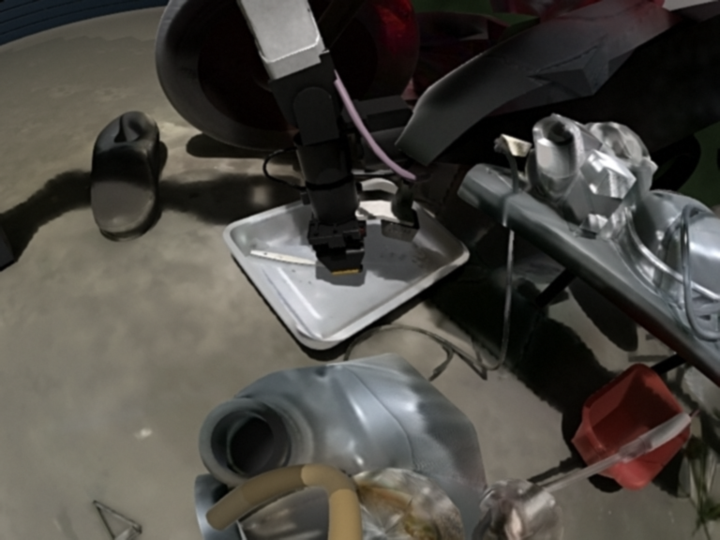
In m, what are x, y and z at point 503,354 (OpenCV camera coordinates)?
(0.162, 0.095, 0.365)

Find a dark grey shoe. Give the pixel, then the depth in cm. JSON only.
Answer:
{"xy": [127, 170], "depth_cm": 43.4}

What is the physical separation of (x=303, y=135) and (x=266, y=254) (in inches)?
8.55

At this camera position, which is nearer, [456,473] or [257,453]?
[257,453]

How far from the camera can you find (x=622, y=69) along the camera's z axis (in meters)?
0.244

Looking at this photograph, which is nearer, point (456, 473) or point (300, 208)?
point (456, 473)

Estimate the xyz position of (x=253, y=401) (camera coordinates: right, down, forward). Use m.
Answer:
(-0.062, 0.077, 0.190)

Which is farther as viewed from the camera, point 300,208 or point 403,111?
point 300,208

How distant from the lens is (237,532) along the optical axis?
0.189 m

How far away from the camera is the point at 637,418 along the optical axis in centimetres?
43.8

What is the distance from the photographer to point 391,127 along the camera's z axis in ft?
1.118

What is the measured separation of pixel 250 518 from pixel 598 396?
441mm

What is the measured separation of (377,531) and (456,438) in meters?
0.116

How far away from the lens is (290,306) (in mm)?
443

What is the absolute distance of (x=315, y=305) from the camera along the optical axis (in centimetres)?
45.4

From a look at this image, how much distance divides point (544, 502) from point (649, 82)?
1.458 ft

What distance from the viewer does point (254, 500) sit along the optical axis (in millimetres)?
136

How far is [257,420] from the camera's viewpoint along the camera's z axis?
0.637 feet

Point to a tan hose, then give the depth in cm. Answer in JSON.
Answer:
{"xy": [331, 478], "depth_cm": 12.0}

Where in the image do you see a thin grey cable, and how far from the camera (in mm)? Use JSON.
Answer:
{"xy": [511, 237], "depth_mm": 299}
